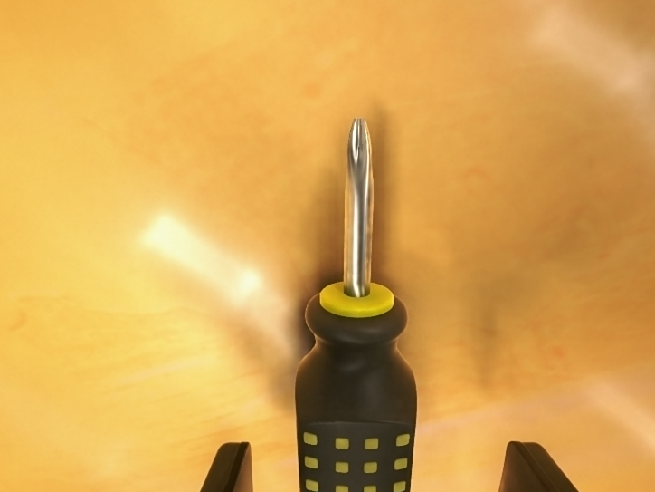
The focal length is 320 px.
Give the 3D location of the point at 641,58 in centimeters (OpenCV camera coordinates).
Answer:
(7.3, -4.3, 7.4)

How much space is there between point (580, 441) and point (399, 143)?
0.113m

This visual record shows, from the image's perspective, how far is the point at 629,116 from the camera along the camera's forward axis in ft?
0.253

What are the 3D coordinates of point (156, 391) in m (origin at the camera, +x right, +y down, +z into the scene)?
(-0.054, 0.046, 0.100)

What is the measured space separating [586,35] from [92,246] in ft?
0.437

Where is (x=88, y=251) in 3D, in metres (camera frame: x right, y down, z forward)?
(-0.066, 0.002, 0.089)

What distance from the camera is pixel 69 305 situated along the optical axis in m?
0.093

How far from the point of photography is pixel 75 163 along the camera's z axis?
0.273ft

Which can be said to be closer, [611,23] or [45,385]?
[611,23]

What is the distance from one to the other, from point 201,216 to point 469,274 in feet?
0.245

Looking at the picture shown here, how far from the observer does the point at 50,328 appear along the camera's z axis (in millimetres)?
95

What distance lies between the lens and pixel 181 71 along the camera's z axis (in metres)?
0.077

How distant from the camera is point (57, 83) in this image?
79 mm

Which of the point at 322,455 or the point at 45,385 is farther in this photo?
the point at 45,385

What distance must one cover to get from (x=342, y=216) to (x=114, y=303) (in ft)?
0.231

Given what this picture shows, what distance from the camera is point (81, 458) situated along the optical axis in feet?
0.352

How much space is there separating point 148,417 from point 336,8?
0.418ft

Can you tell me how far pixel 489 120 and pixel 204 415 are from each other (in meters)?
0.119

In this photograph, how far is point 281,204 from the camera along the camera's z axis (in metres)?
0.084

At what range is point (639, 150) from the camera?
7.9 cm
